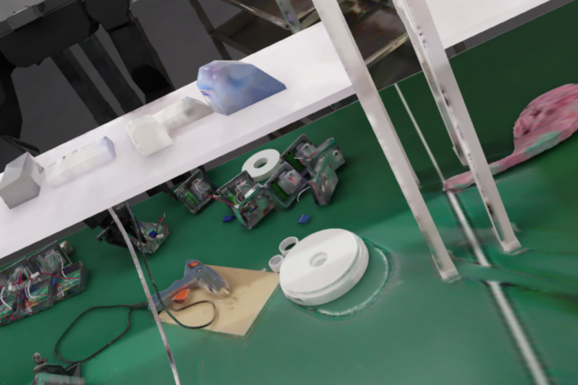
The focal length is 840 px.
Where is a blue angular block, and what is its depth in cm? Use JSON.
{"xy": [240, 77], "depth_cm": 150.2}
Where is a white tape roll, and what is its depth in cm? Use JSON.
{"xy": [335, 243], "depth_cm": 185.1}
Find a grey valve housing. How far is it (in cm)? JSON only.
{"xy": [194, 187], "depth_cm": 220.8}
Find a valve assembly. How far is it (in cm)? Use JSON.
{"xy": [289, 189], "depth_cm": 207.7}
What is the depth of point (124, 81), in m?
2.683
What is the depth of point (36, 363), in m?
1.844
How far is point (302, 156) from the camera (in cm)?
213.9
